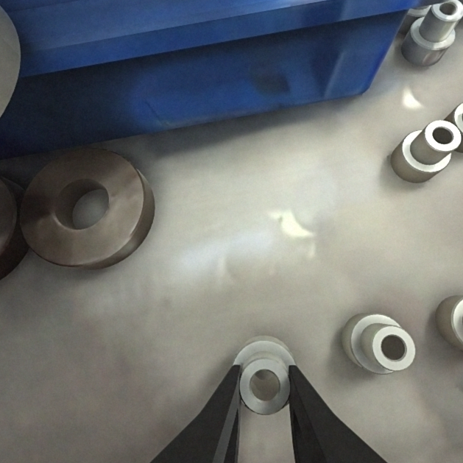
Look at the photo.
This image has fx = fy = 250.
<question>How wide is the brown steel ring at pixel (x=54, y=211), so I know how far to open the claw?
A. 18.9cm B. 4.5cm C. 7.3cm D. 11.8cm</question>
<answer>C</answer>
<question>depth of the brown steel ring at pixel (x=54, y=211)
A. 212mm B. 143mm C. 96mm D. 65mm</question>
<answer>B</answer>
